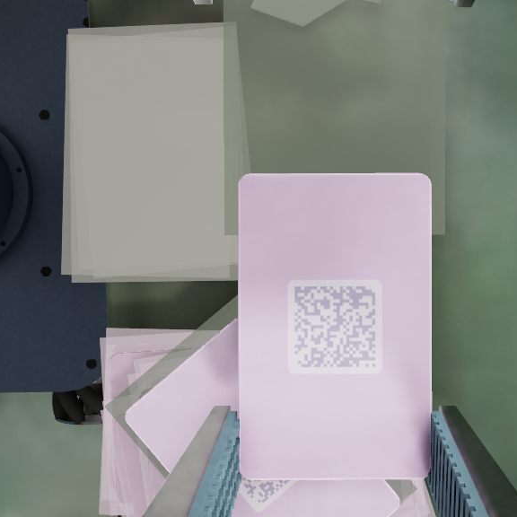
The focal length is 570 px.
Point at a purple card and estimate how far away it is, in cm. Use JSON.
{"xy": [321, 412], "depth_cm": 16.0}
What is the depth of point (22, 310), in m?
0.689
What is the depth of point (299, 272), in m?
0.160
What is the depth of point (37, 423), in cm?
96.5
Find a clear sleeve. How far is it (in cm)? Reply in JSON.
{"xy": [161, 368], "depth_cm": 19.6}
